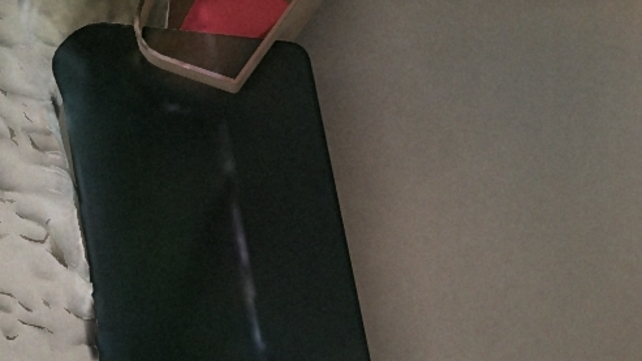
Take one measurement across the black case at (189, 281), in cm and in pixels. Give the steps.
Physical size: about 21.8 cm
Opposite edges: (95, 301), (348, 250)
Size in the image = sqrt((348 - 95)^2 + (301 - 250)^2) = 258 px
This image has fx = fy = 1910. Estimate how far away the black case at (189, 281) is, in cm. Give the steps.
Depth = focal length * physical size / size in the image = 1910 * 21.8 / 258 = 161.4 cm
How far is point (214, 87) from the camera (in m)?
1.617
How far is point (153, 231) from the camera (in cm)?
161.0
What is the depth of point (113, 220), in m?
1.610
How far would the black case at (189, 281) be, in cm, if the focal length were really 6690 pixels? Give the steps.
Depth = focal length * physical size / size in the image = 6690 * 21.8 / 258 = 565.3 cm
